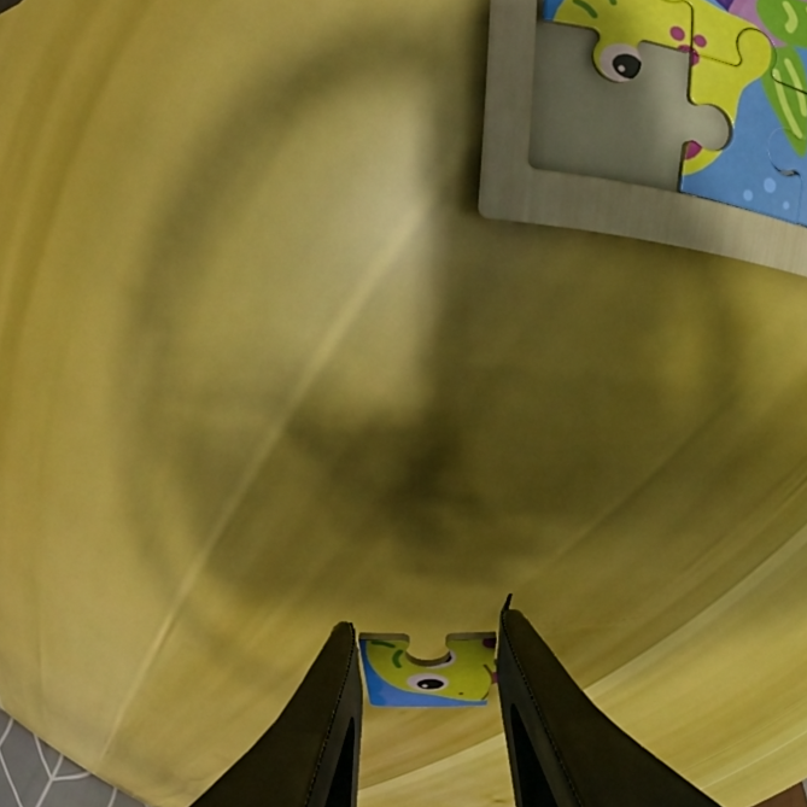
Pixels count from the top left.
Lateral shift needed to align the end effector with the sea turtle puzzle board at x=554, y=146?
(A) right 24 mm
(B) left 24 mm
(A)
The sea turtle puzzle board: does the gripper go up or down in its camera picture to point straight at it?
(A) down
(B) up
(B)
Tell me whether the jaws would still fall short of the sea turtle puzzle board once pushed 50 mm along their axis.
(A) Yes
(B) No
(B)
